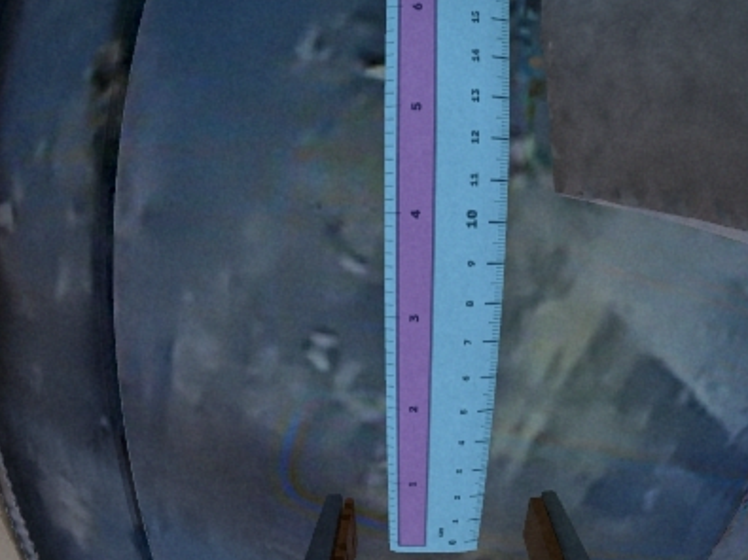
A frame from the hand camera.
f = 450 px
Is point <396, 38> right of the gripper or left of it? left
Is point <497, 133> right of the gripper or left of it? right
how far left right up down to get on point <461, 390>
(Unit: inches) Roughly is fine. 0 inches right, 1 inch up
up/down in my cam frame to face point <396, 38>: up
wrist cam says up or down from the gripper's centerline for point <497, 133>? up
